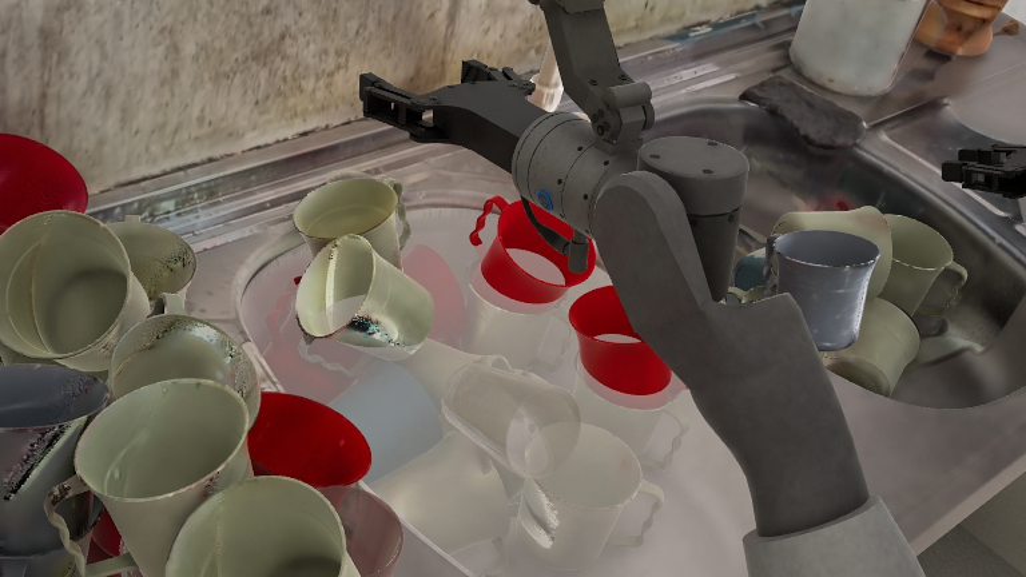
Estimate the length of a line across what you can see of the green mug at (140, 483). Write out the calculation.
True size ≈ 11.4 cm
Endpoints: (74, 558), (228, 386)
Size in the image = sqrt((228 - 74)^2 + (558 - 386)^2) = 231 px
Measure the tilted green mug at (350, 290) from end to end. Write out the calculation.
True size ≈ 10.0 cm
Endpoints: (298, 290), (427, 290)
Size in the image = 427 - 298 = 129 px
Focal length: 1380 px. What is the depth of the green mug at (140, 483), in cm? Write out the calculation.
Distance from the camera = focal length * true size / size in the image = 1380 * 11.4 / 231 = 68.1 cm
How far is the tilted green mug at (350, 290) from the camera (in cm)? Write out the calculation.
Distance from the camera = focal length * true size / size in the image = 1380 * 10.0 / 129 = 107.0 cm
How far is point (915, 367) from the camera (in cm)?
134.3
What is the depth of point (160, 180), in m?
1.074
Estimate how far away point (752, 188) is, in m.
1.509
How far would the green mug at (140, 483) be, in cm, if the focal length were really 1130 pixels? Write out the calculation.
Distance from the camera = focal length * true size / size in the image = 1130 * 11.4 / 231 = 55.8 cm
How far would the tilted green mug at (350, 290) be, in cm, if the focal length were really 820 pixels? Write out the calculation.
Distance from the camera = focal length * true size / size in the image = 820 * 10.0 / 129 = 63.6 cm
